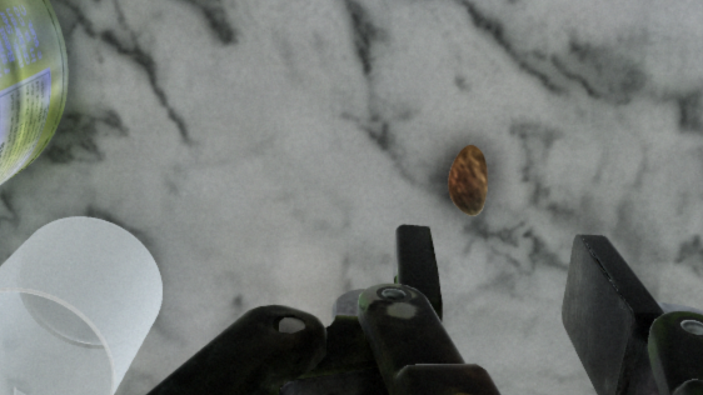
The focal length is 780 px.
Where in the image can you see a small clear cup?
(89, 300)

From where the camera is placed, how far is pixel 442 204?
234mm

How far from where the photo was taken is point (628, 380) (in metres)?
0.136

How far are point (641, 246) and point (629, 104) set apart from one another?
0.148ft

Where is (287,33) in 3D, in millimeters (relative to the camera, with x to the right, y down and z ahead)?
(-18, -46, 218)

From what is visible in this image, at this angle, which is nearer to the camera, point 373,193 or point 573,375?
point 373,193

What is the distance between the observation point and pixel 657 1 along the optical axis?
21.2 cm

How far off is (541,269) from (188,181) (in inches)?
4.39

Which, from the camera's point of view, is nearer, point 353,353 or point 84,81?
point 353,353

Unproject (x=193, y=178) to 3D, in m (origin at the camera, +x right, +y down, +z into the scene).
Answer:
(-0.048, -0.006, 0.233)

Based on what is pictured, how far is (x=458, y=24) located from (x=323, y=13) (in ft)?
0.123

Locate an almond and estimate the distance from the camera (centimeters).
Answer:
(463,198), 22.4 centimeters

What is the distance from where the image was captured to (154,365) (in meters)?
0.257

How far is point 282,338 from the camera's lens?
0.373ft

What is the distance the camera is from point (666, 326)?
0.123m

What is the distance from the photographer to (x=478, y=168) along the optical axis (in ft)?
0.729

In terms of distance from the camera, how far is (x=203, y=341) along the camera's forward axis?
253mm

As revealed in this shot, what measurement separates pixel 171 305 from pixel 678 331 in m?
0.168

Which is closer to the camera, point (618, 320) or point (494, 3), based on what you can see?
point (618, 320)
